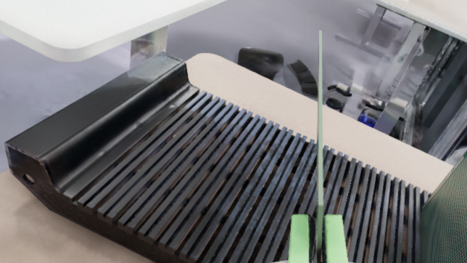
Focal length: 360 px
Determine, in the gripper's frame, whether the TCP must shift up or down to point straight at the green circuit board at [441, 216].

down

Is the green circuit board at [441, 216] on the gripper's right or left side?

right

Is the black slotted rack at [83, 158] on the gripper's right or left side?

left

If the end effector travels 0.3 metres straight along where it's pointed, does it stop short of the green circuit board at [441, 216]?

no

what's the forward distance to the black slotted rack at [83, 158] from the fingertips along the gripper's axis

4.1 inches

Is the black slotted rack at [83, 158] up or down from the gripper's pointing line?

down

